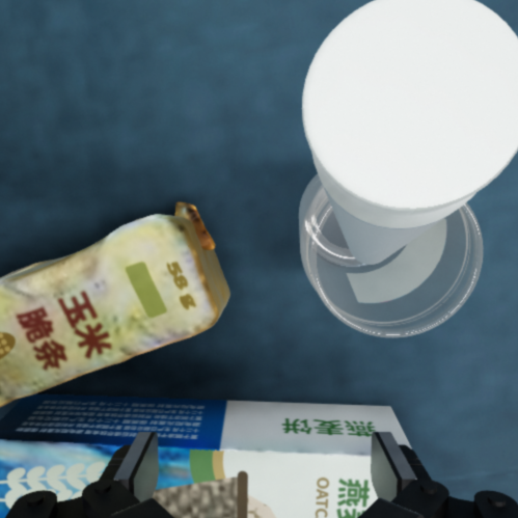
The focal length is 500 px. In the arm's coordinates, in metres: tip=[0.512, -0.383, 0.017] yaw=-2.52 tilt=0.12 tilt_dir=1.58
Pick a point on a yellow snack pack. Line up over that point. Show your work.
Yellow snack pack: at (158, 290)
Where the gripper would land: (272, 368)
Offset right in the picture ≈ -0.049 m
Offset up in the picture ≈ 0.059 m
Picture right, in the arm's axes = (cos(yaw), sin(yaw)) = (cos(-2.52), sin(-2.52)) = (-0.813, -0.582)
Picture up, in the arm's axes = (-sin(yaw), cos(yaw)) = (0.582, -0.813)
Move = offset right × picture right + offset up × picture up = -0.049 × (-0.813, -0.582) + 0.059 × (0.582, -0.813) = (0.074, -0.019) m
New position = tip + move = (0.512, -0.383) + (0.074, -0.019) = (0.586, -0.402) m
Length of the move = √(0.074² + (-0.019)²) = 0.076 m
Lined up before the move (within 0.02 m)? 0.076 ≥ 0.02, so no
